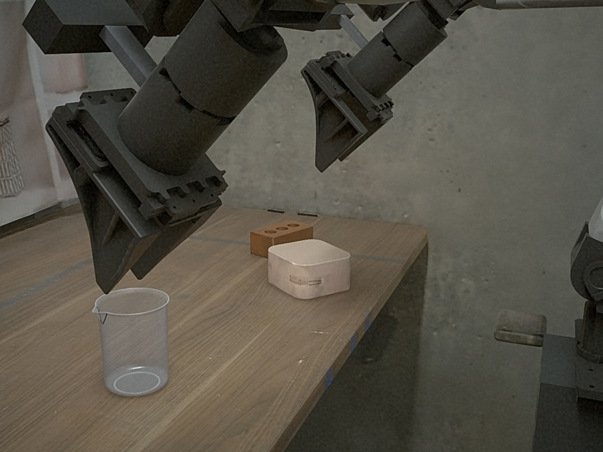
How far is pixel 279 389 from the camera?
779 mm

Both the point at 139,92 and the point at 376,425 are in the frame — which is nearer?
the point at 139,92

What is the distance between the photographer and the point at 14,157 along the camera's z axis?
1.321 m

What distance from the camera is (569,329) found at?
4.406 feet

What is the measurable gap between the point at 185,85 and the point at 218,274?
0.728 metres

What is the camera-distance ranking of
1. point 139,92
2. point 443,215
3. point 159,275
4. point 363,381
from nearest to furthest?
point 139,92, point 159,275, point 443,215, point 363,381

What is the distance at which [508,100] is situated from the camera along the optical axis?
128.8 centimetres

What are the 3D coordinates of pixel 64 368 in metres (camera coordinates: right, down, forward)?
(-0.266, 0.161, 0.820)

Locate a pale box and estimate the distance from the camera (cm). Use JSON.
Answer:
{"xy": [319, 263], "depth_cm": 102.5}

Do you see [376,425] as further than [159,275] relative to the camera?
Yes

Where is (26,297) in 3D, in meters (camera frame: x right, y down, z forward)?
(-0.389, 0.101, 1.028)

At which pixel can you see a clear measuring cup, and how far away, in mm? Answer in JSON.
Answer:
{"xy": [145, 322], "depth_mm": 736}

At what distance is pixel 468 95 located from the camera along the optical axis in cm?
131.1

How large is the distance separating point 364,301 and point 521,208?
1.485 ft

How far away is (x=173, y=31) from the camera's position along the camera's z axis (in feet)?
1.461

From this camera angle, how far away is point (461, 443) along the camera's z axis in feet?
4.834

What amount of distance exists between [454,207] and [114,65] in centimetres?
77.8

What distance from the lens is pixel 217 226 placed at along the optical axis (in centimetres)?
139.1

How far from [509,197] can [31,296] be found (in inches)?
32.65
